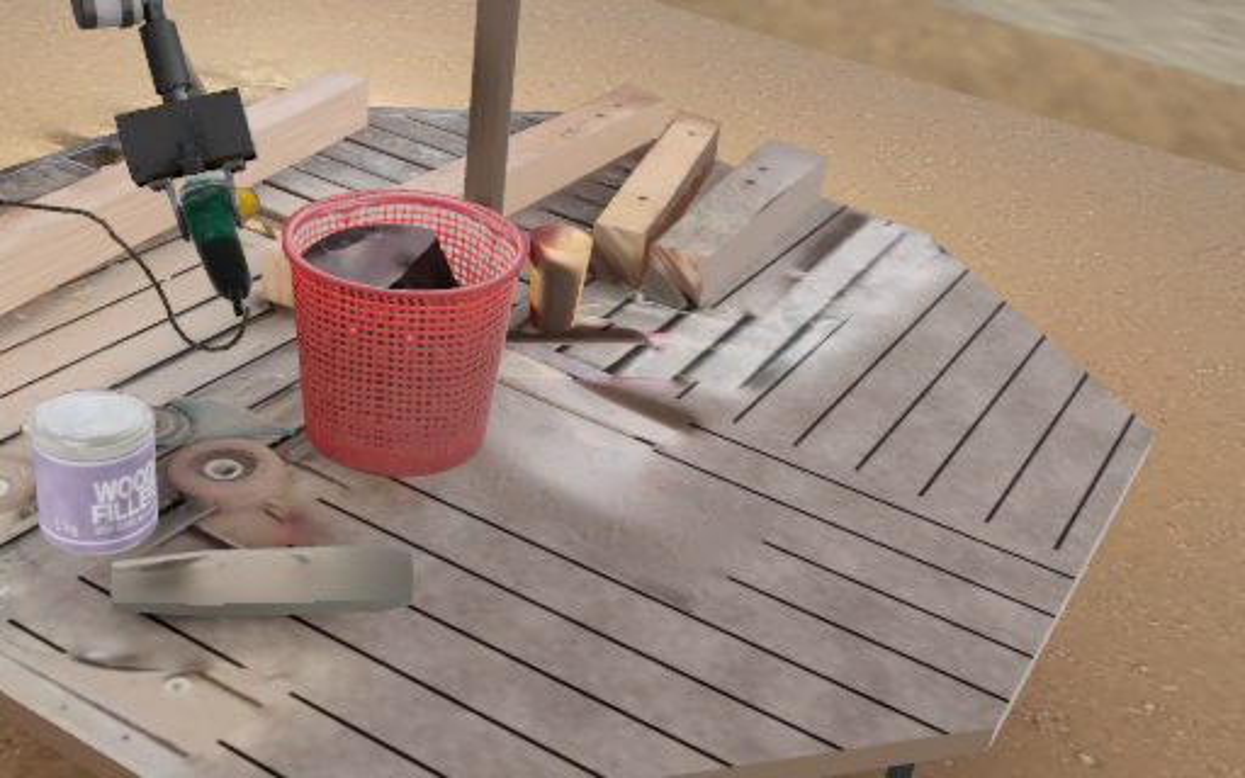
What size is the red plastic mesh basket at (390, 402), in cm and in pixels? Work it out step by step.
Actual size ≈ 32.1 cm
Edge pixels: (404, 189), (404, 475)
Apparent size = 475 - 189 = 286 px
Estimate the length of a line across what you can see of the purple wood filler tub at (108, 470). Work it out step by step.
Actual size ≈ 10.6 cm
Edge pixels: (34, 473), (155, 469)
Apparent size = √((155 - 34)² + (473 - 469)²) = 121 px
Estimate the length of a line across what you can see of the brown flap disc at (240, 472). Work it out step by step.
Actual size ≈ 11.8 cm
Edge pixels: (165, 472), (284, 472)
Apparent size = 284 - 165 = 119 px
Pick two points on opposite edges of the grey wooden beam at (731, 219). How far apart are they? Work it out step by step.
Actual size ≈ 11.4 cm
Edge pixels: (707, 193), (761, 251)
Apparent size = √((761 - 707)² + (251 - 193)²) = 79 px
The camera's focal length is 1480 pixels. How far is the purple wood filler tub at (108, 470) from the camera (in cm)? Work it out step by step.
Depth = focal length × actual size / apparent size = 1480 × 10.6 / 121 = 129.7 cm
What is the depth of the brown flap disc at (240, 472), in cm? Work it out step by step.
Depth = focal length × actual size / apparent size = 1480 × 11.8 / 119 = 146.8 cm
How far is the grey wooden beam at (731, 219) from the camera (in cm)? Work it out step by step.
Depth = focal length × actual size / apparent size = 1480 × 11.4 / 79 = 213.6 cm
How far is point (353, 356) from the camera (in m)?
1.48
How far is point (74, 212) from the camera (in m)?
1.77
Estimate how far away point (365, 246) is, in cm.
156.0
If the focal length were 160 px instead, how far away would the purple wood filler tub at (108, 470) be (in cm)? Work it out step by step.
Depth = focal length × actual size / apparent size = 160 × 10.6 / 121 = 14.0 cm
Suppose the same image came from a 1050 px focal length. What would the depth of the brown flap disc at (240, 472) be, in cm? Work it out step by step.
Depth = focal length × actual size / apparent size = 1050 × 11.8 / 119 = 104.1 cm
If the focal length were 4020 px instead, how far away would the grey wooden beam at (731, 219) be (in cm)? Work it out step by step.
Depth = focal length × actual size / apparent size = 4020 × 11.4 / 79 = 580.1 cm
